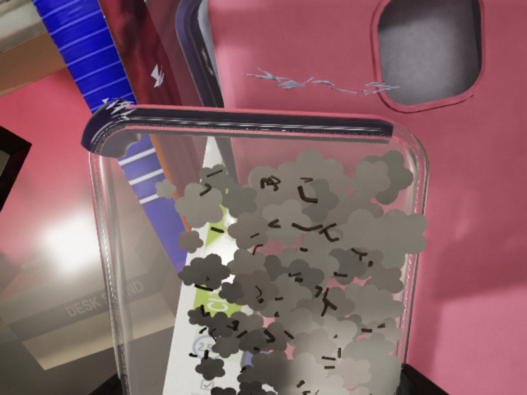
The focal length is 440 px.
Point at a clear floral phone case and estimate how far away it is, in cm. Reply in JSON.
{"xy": [213, 220], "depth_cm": 8.6}
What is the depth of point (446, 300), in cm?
12.8
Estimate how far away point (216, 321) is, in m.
0.095
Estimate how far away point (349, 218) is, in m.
0.087
